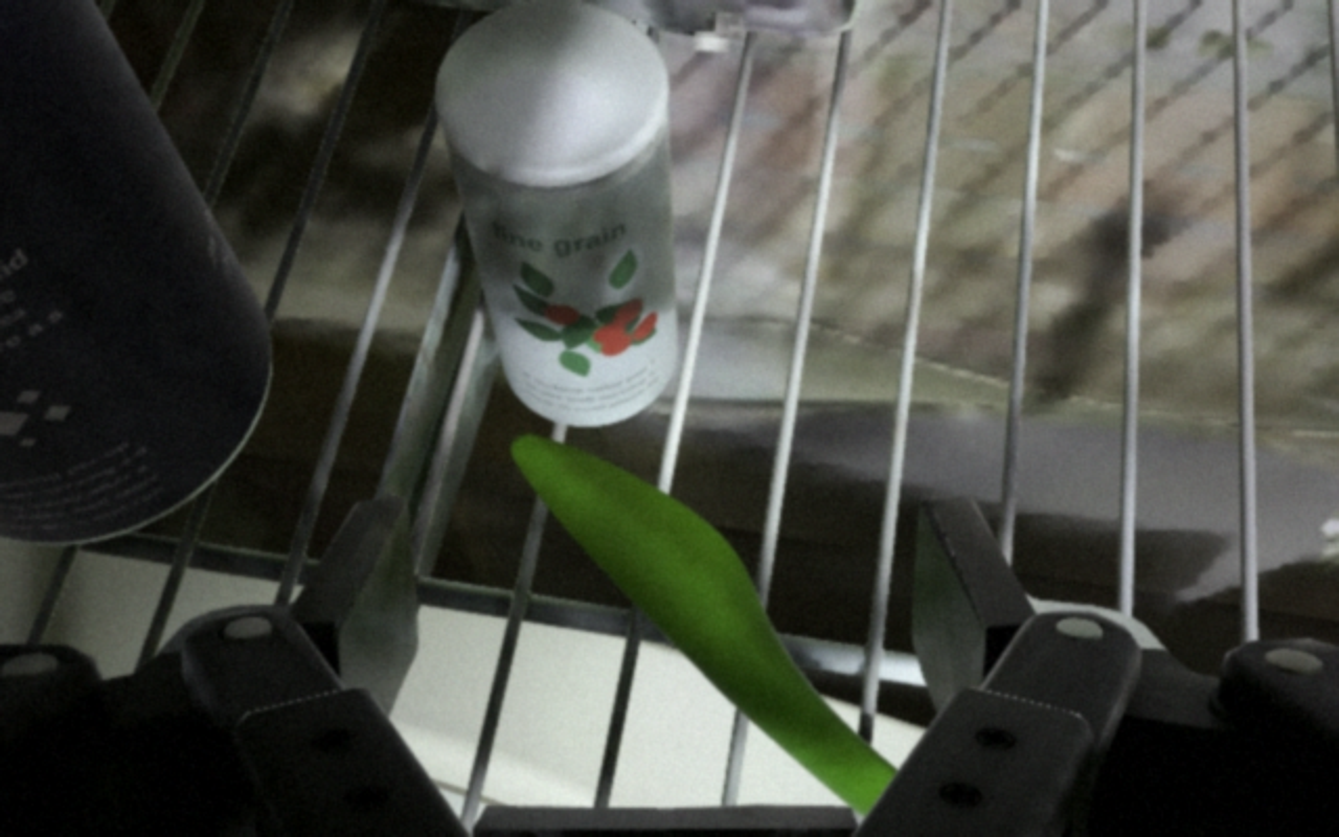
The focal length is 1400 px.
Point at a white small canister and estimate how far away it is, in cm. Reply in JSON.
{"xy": [580, 78], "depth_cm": 24.8}
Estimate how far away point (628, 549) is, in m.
0.297
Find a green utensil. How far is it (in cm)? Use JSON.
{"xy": [727, 635], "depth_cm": 28.0}
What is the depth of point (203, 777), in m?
0.131
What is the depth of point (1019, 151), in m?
0.556
